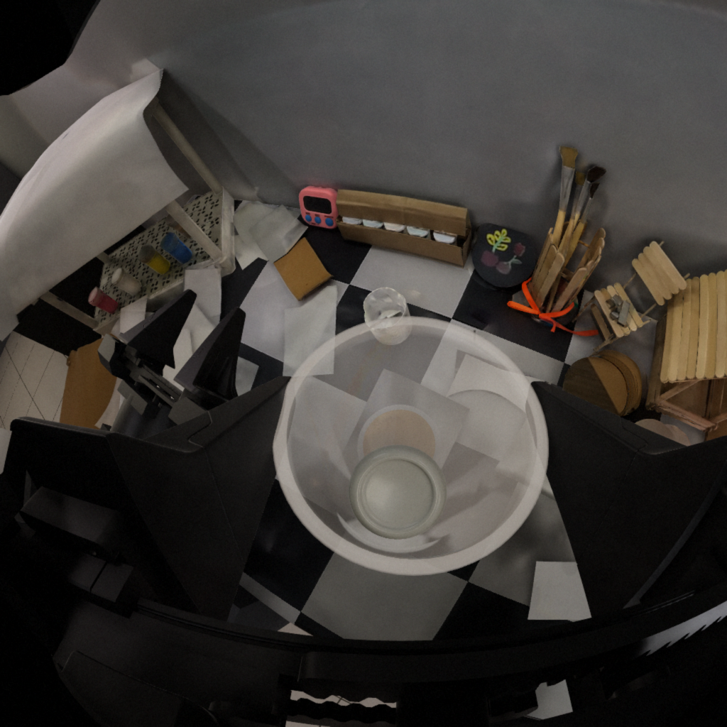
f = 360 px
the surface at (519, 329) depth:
0.392m
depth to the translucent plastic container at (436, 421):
0.148m
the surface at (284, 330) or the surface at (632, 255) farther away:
the surface at (284, 330)
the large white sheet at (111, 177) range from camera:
0.293m
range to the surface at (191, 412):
0.207m
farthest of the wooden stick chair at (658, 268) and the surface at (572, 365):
the surface at (572, 365)
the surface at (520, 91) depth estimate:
0.217m
